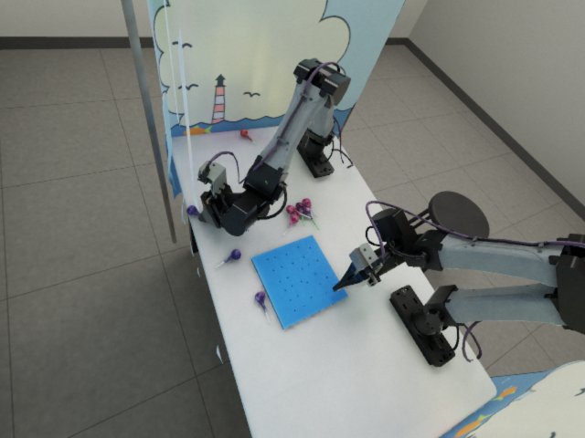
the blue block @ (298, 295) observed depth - 735mm
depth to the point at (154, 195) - 1637mm
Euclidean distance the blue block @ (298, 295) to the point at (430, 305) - 306mm
